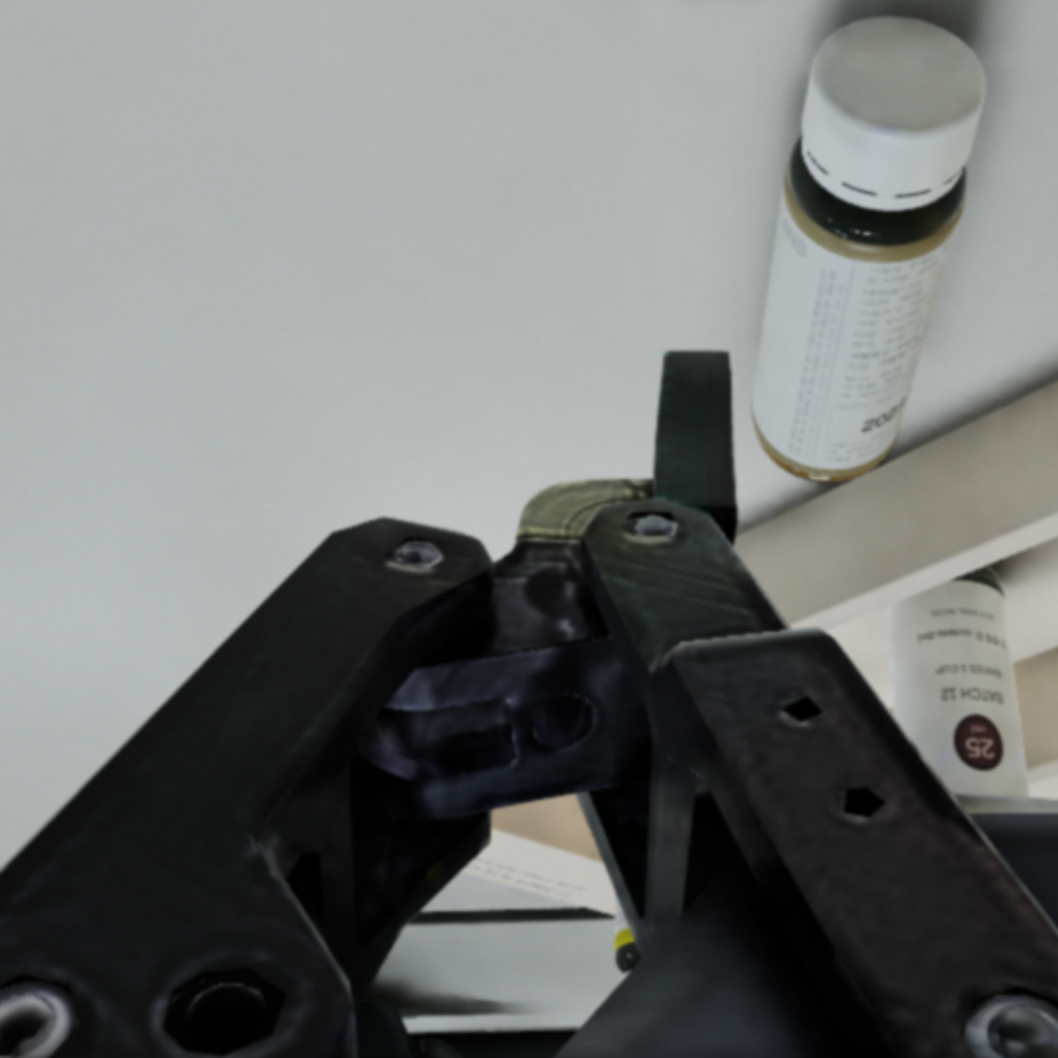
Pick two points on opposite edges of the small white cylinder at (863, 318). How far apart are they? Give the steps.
True span ≈ 2.3 cm
Edge pixels: (766, 299), (926, 331)
Apparent span = sqrt((926 - 766)^2 + (331 - 299)^2) = 163 px
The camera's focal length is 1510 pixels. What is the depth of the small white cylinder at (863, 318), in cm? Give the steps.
Distance = focal length * true span / apparent span = 1510 * 2.3 / 163 = 21.3 cm
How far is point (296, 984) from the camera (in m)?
0.08
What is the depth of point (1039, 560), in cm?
30.7
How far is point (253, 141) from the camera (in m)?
0.21
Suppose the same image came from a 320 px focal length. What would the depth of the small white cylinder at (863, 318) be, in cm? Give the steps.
Distance = focal length * true span / apparent span = 320 * 2.3 / 163 = 4.5 cm
